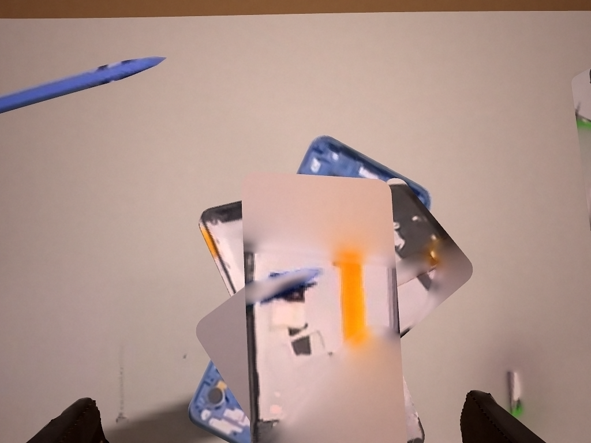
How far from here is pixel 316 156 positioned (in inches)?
8.30

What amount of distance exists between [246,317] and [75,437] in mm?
113

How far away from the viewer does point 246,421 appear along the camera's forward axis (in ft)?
0.658

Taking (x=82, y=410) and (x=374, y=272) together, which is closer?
(x=82, y=410)

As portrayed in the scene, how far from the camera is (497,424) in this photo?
0.265ft

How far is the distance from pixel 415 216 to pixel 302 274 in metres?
0.070

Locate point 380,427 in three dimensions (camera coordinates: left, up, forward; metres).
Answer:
(-0.044, -0.106, 0.192)

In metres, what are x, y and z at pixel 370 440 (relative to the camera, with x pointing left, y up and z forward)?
(-0.039, -0.113, 0.191)

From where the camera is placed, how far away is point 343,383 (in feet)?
0.630

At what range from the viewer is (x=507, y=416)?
8.3cm

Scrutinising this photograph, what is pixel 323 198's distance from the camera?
0.645 ft

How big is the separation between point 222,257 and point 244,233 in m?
0.029

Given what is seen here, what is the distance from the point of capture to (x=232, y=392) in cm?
19.4

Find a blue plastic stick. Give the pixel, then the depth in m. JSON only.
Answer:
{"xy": [50, 91], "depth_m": 0.216}

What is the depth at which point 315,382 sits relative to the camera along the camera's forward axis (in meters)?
0.191

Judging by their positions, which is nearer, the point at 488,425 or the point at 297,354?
the point at 488,425
